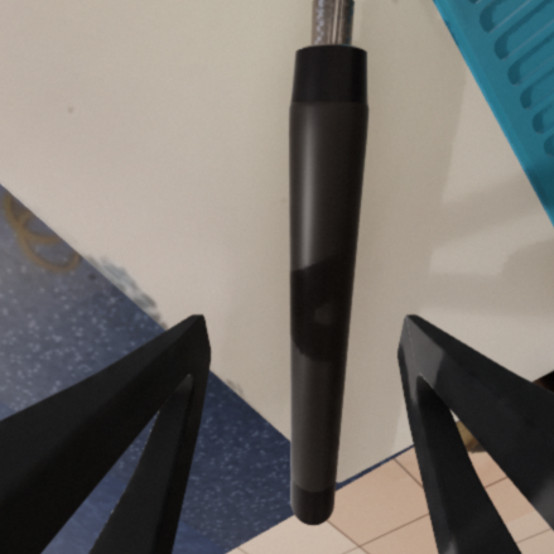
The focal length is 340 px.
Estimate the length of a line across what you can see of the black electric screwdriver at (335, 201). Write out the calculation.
Physical size ≈ 1.7 cm
Endpoints: (289, 199), (360, 203)
Apparent size = √((360 − 289)² + (203 − 199)²) = 71 px
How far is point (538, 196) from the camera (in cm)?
9.3
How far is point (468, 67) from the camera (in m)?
0.082
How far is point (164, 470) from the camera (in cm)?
6.8
